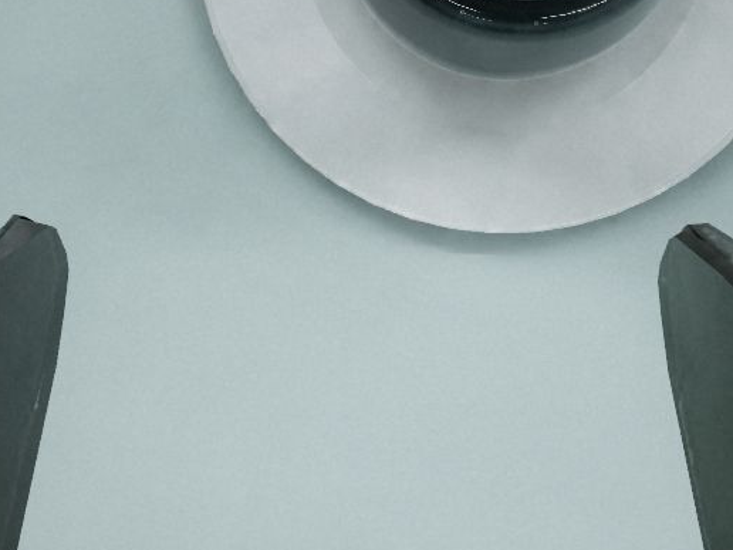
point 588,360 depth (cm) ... 25.3
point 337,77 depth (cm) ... 24.9
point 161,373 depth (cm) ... 25.5
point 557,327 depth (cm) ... 25.3
